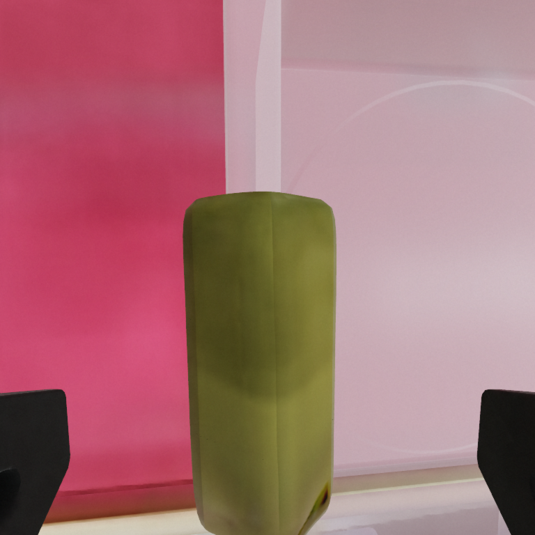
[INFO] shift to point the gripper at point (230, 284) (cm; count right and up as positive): -1, 2
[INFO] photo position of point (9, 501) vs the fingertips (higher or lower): lower
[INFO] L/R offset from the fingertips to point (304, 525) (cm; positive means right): 1
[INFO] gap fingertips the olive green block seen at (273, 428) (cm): 3
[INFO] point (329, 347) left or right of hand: right
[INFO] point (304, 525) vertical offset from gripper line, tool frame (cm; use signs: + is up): -5
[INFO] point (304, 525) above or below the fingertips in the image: below
